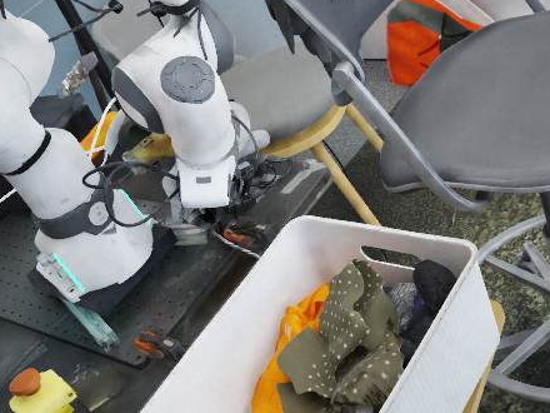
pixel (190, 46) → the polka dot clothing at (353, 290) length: 38.7 cm
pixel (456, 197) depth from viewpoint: 122.2 cm
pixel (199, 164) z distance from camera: 113.1 cm
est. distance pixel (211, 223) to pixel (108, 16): 115.3 cm
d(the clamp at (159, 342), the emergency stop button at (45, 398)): 16.4 cm
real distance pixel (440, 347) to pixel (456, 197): 34.8 cm
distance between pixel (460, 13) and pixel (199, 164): 182.3 cm
